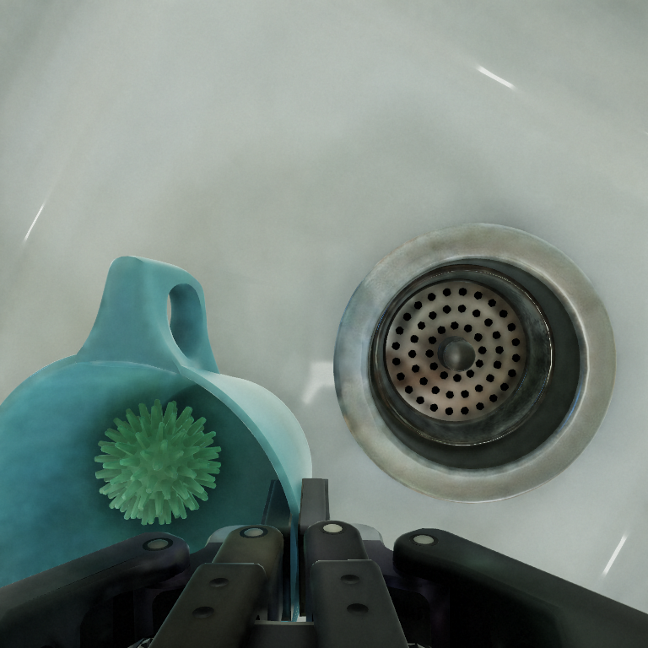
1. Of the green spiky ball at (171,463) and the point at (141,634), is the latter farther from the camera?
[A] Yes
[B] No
B
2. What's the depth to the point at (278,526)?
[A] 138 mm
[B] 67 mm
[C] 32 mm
A
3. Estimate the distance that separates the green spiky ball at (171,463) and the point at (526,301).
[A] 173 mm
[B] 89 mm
A
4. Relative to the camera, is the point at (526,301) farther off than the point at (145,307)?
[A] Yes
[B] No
A
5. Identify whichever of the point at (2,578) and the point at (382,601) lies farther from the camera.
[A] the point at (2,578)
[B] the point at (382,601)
A
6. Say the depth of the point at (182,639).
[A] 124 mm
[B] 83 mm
B
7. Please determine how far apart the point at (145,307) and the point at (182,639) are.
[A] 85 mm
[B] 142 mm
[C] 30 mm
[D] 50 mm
A
